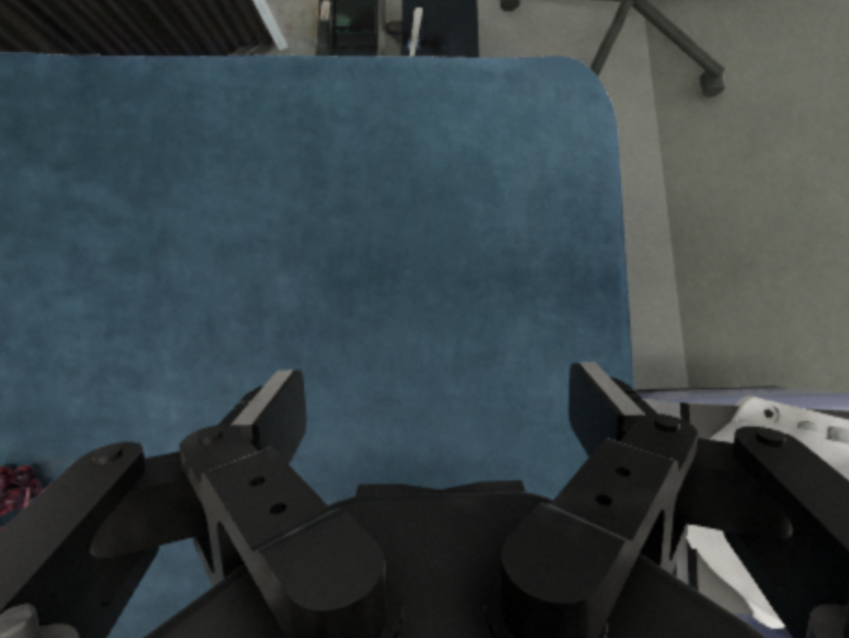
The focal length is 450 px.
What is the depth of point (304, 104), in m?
0.475
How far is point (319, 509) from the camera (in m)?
0.069
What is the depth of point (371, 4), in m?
1.110
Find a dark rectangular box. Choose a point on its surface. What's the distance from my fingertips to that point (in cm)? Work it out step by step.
Where the fingertips would meet: at (436, 388), depth: about 15.1 cm
Dark rectangular box: at (429, 25), depth: about 114.9 cm
Forward = object depth - fingertip depth = 114.9 - 15.1 = 99.8 cm
Right of the fingertips: about -1.3 cm
Down from the fingertips: about -69.1 cm
Total distance = sqrt(forward^2 + right^2 + down^2) = sqrt(99.8^2 + (-1.3)^2 + (-69.1)^2) = 121.4 cm
